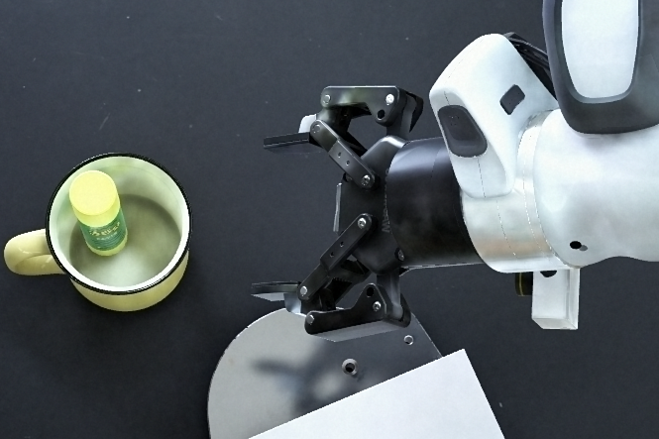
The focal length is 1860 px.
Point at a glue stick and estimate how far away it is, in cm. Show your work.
Position in the image: (108, 242)
Opposite edges: (85, 239), (125, 227)
Span in pixels = √((125 − 85)² + (239 − 227)²) = 42 px
True span ≈ 2.8 cm
Distance = focal length × true span / span in pixels = 1860 × 2.8 / 42 = 124.0 cm
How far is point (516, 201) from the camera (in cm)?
98.8
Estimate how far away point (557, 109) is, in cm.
100.4
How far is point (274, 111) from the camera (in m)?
1.322
